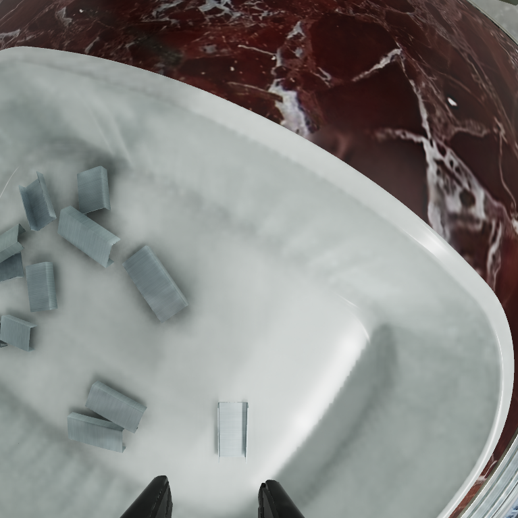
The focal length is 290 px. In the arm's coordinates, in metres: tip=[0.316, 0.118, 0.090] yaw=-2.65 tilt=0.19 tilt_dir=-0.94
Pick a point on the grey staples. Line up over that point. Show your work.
Grey staples: at (229, 417)
Going straight down, the gripper lands at: (218, 435)
Offset right in the picture ≈ 0.004 m
Offset up in the picture ≈ 0.006 m
Picture right, in the arm's axes = (cos(yaw), sin(yaw)) = (cos(-2.65), sin(-2.65)) = (-0.882, -0.472)
Picture up, in the arm's axes = (-sin(yaw), cos(yaw)) = (0.472, -0.882)
Move = offset right * picture right + offset up * picture up = 0.004 * (-0.882, -0.472) + 0.006 * (0.472, -0.882) = (-0.001, -0.007) m
Target = tip + move = (0.316, 0.118) + (-0.001, -0.007) = (0.315, 0.111) m
Distance to move = sqrt((-0.001)^2 + (-0.007)^2) = 0.007 m
Lined up before the move (within 0.02 m)? 0.007 < 0.02, so yes
